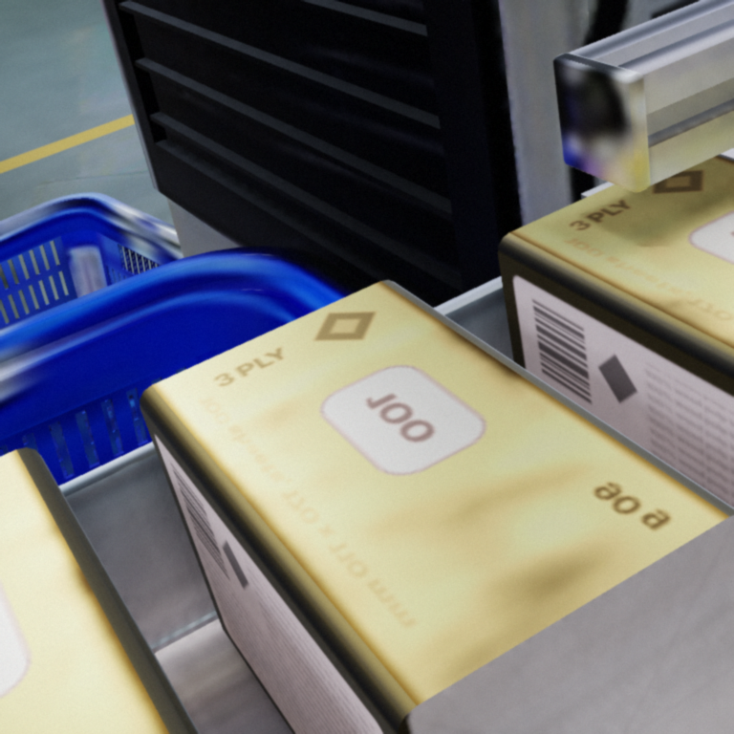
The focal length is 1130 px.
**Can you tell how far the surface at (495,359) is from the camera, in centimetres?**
I'd estimate 23.8 cm.

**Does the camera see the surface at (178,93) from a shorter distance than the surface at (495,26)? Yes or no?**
No

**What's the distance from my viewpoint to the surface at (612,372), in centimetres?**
About 26.1 cm.

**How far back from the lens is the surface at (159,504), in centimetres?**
Looks like 28.5 cm.

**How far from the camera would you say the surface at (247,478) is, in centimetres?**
About 22.0 cm from the camera.

